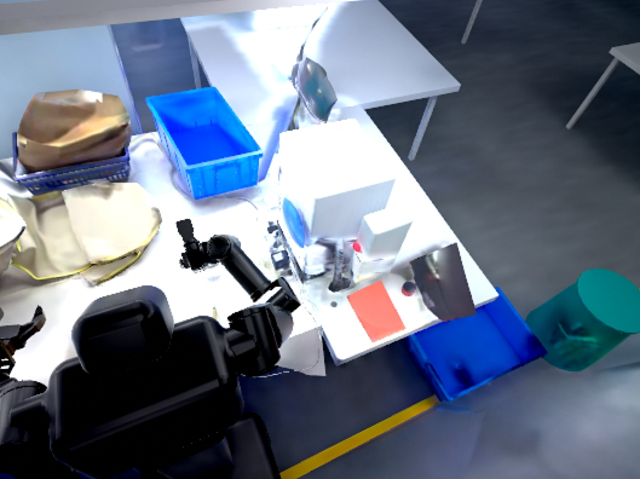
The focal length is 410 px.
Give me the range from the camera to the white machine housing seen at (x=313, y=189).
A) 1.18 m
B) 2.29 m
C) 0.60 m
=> A)
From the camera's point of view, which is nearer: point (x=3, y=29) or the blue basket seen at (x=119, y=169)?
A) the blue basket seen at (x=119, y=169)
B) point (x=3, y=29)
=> B)
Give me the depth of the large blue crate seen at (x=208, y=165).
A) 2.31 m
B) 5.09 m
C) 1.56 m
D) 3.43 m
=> C)
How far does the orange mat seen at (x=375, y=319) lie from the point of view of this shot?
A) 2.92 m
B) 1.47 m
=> B)
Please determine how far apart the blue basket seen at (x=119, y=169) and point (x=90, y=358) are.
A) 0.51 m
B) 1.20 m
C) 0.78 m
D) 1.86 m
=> B)
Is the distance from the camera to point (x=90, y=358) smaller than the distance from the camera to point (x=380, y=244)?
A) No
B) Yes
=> B)
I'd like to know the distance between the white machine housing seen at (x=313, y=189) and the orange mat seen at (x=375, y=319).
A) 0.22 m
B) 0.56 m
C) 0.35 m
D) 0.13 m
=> B)
